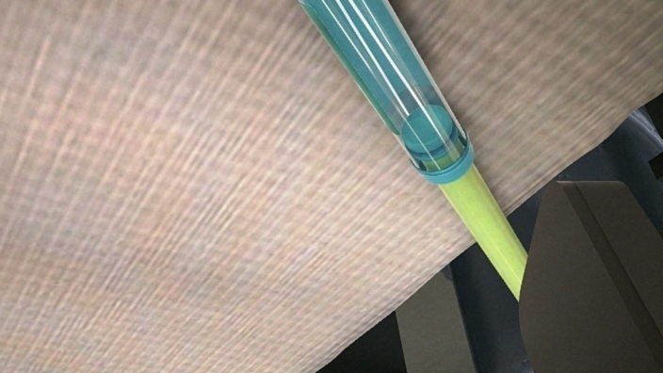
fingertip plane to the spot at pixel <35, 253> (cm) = 25.2
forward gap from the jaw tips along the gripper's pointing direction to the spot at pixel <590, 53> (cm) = 24.0
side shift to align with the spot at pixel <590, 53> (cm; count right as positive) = +13.3
